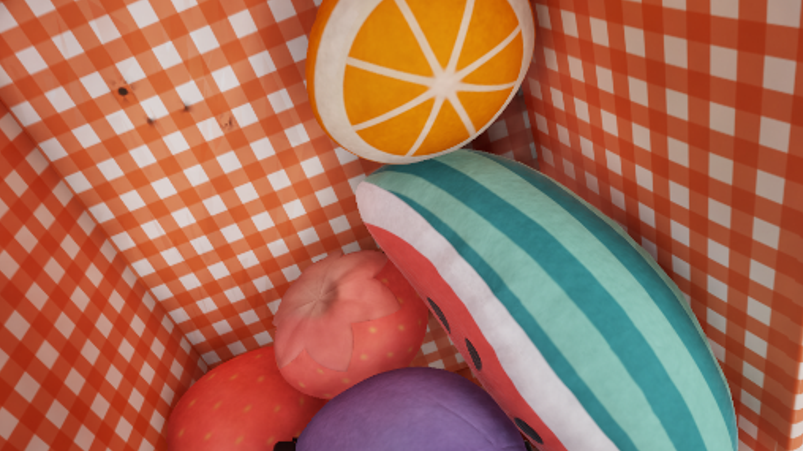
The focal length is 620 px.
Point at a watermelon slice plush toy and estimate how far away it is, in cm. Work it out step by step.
Pixel: (460, 222)
Opposite edges: (488, 392), (651, 256)
Size in the image = sqrt((651 - 488)^2 + (392 - 256)^2) = 212 px
Actual size: about 5.0 cm
Distance from the camera = focal length * actual size / size in the image = 620 * 5.0 / 212 = 14.6 cm
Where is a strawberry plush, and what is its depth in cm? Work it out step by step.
Pixel: (323, 315)
Opposite edges: (319, 259), (369, 376)
Size in the image = sqrt((369 - 319)^2 + (376 - 259)^2) = 127 px
Actual size: about 3.7 cm
Distance from the camera = focal length * actual size / size in the image = 620 * 3.7 / 127 = 18.1 cm
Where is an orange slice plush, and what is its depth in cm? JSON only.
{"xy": [391, 45], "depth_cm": 12.8}
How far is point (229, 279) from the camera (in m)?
0.200
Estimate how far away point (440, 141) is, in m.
0.147
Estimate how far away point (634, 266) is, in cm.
14.0
